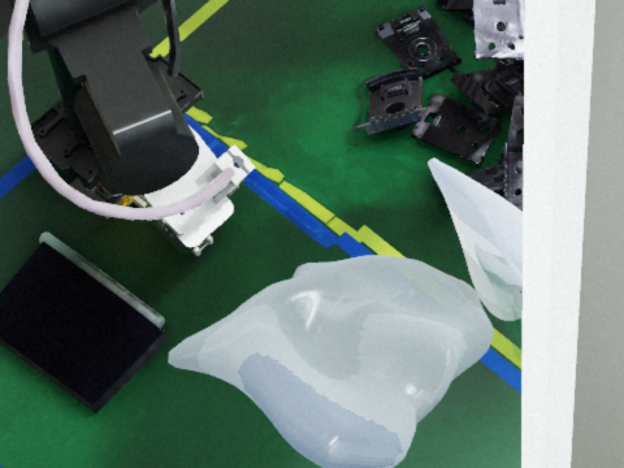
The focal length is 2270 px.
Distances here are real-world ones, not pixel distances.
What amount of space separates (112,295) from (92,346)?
0.125 ft

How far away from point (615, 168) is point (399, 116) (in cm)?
89.5

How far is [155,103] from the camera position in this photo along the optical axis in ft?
4.254

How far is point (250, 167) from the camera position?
1.403 m

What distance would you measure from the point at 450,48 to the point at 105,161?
0.337 meters

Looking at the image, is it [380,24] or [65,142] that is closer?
[65,142]

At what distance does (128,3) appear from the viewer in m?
1.332

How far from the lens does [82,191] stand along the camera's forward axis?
1486 mm

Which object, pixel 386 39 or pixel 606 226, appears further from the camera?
pixel 386 39

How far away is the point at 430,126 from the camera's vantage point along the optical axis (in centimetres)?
152.5

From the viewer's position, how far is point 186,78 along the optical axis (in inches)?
57.15

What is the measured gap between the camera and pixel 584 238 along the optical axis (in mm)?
657

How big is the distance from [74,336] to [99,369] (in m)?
0.030

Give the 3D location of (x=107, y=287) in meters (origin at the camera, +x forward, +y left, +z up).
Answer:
(1.475, 0.133, -0.035)

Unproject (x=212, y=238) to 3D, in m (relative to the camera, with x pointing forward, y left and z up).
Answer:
(1.497, 0.066, -0.003)

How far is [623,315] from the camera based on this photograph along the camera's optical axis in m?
0.673

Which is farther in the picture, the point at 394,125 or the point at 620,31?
the point at 394,125
